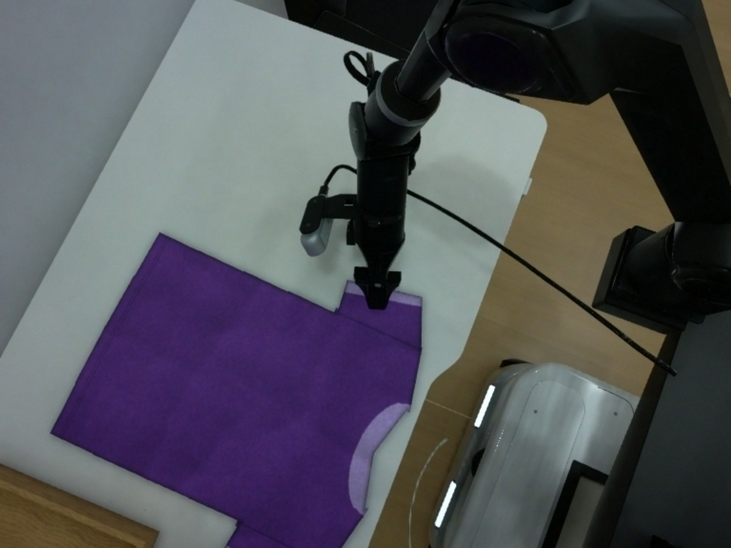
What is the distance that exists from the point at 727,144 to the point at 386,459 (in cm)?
52.5

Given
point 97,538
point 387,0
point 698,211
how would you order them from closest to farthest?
point 698,211, point 97,538, point 387,0

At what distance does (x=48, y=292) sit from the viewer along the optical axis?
0.728 metres

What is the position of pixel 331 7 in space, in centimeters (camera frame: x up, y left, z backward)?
(54.4, 6.9, -103.6)

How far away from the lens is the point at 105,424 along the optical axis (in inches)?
27.00

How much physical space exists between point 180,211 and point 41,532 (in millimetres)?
461

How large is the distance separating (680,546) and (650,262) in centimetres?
28.8

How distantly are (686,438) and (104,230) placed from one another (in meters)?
0.786

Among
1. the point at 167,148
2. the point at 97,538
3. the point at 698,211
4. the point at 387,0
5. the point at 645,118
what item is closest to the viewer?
the point at 645,118

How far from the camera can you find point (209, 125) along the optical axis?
2.542 ft

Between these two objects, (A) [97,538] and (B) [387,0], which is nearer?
(A) [97,538]

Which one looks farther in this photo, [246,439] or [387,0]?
[387,0]

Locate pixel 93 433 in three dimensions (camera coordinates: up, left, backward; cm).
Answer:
(-21.4, 36.6, -68.4)

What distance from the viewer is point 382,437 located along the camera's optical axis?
0.677m

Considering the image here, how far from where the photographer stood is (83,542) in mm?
658

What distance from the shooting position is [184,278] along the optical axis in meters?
0.723

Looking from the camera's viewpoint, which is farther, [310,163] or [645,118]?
[310,163]

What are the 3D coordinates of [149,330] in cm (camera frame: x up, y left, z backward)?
(-7.9, 30.1, -71.0)

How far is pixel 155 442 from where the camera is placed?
68.0 centimetres

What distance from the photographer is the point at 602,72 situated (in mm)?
268

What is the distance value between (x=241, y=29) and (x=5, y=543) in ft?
2.620

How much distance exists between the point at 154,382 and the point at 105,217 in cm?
25.7

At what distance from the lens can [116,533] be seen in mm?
623
